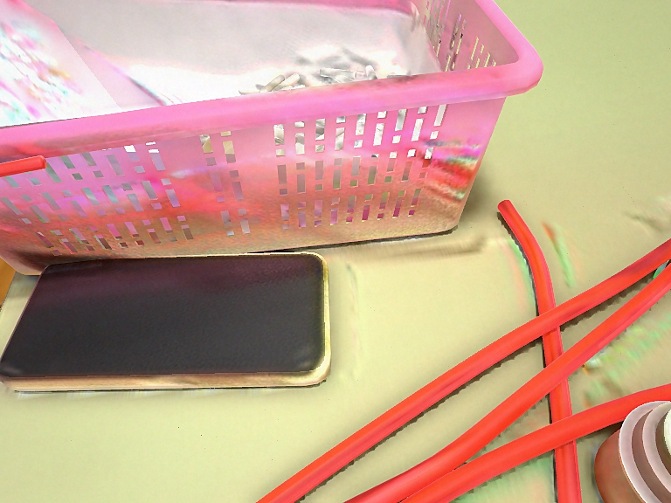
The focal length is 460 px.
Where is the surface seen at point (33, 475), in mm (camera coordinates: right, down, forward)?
(-137, 102, 209)

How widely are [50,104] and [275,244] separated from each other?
204mm

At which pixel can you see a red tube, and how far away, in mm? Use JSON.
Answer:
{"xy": [396, 416], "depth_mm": 210}

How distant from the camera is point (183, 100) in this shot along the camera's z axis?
382mm

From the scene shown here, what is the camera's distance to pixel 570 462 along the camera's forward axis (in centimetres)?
19.8

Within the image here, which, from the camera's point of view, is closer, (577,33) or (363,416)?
(363,416)

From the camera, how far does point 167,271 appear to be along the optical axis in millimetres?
268

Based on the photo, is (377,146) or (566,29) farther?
(566,29)

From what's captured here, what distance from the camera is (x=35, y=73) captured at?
33.0 centimetres

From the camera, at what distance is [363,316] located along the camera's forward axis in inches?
10.19

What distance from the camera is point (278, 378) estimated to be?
0.23 metres

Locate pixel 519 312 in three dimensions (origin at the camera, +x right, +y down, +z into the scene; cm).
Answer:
(10.3, 3.4, 25.8)

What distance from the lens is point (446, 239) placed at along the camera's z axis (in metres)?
0.29

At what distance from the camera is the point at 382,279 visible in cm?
27.5

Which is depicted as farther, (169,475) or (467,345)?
(467,345)

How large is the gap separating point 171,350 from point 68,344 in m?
0.06

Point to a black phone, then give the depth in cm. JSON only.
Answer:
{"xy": [101, 302], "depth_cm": 25.5}

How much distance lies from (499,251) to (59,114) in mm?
325

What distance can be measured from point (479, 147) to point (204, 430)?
7.97 inches
